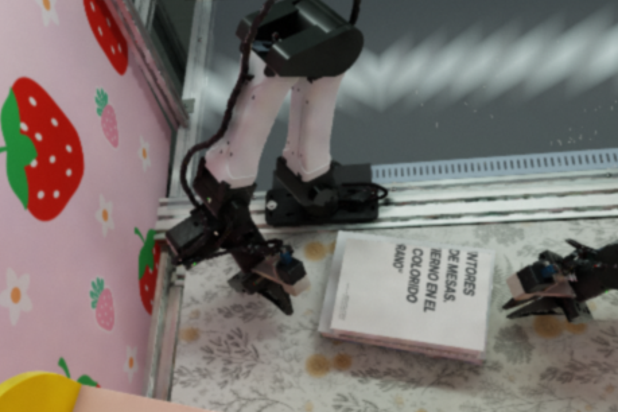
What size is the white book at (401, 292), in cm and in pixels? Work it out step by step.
Real span: about 21.7 cm
Edge pixels: (339, 283), (487, 306)
Span in the image = sqrt((487 - 339)^2 + (306 - 283)^2) = 150 px
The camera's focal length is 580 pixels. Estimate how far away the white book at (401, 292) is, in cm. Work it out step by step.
Distance = focal length * real span / span in the image = 580 * 21.7 / 150 = 83.9 cm
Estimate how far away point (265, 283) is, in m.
0.88
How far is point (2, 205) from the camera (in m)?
0.64
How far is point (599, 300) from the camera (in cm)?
89.3
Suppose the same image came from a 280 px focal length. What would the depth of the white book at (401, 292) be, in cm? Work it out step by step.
Distance = focal length * real span / span in the image = 280 * 21.7 / 150 = 40.5 cm
